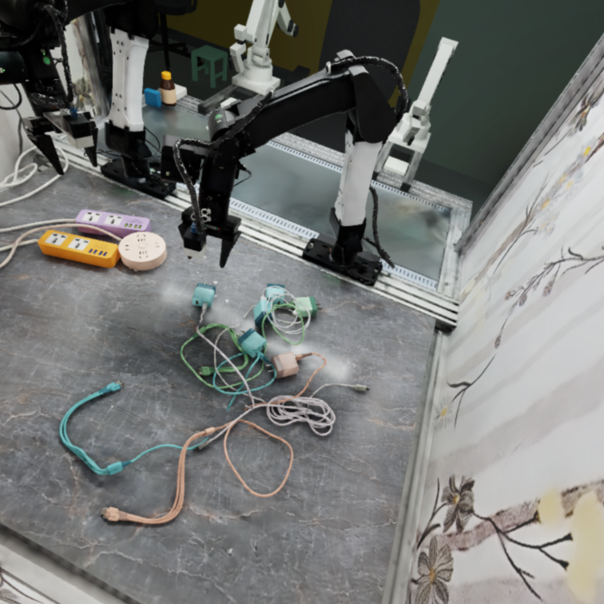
**Where along the depth axis is the purple power strip at (107, 220), counting from the camera, in centimeters? Leave out the unit.**
85.2

**Could you estimate how far the orange power strip at (91, 248) is from the camera, in centimeters? Leave out the unit.**
79.2

**By how much does the camera's distance to the pink round power strip at (137, 257) exceed its distance to the surface at (396, 539), in centimeters? Leave out the unit.**
20.0

**In three-dimensional space, how far apart are the teal plug at (204, 292) and the orange power strip at (91, 248), in centimeters? Leave out the unit.**
27.2

